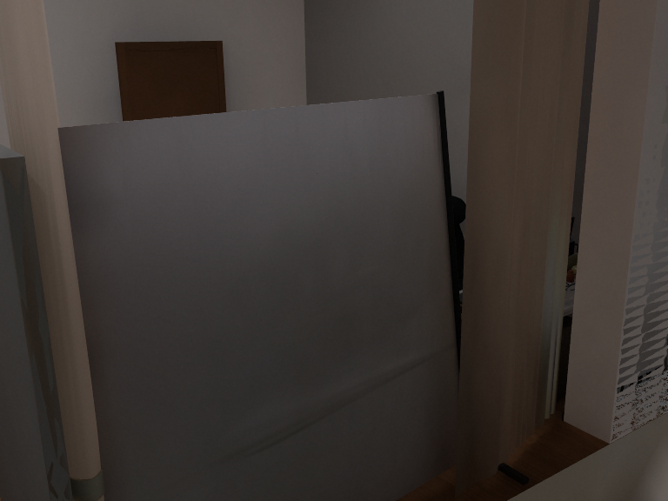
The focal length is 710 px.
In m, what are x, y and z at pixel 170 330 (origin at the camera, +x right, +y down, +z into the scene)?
(-0.525, 0.256, 2.269)

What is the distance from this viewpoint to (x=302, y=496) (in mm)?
2834

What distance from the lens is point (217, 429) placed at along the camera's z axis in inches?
97.50

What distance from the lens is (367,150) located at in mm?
2679

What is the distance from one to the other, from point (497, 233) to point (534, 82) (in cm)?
69.1

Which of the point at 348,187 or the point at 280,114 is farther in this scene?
the point at 348,187

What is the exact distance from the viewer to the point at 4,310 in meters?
2.06

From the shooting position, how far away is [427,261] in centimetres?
305.0

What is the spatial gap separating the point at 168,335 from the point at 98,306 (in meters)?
0.27

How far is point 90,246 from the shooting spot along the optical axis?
2032mm

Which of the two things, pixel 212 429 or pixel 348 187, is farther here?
pixel 348 187

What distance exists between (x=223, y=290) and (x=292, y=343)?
39.7cm

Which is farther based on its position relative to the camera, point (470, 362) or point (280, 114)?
point (470, 362)

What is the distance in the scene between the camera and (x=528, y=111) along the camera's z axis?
3.08 m

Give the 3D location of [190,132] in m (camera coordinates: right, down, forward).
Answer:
(-0.440, -0.363, 2.170)

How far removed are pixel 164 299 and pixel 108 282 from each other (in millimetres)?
203

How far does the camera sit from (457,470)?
10.698ft

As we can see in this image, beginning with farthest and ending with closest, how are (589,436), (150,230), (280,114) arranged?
1. (589,436)
2. (280,114)
3. (150,230)

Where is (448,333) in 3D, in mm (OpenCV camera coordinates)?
(528, 384, 3257)

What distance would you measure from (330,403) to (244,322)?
600 mm

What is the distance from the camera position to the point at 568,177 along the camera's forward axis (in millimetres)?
3587

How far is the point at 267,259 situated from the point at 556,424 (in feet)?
7.66

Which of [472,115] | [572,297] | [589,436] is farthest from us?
[572,297]
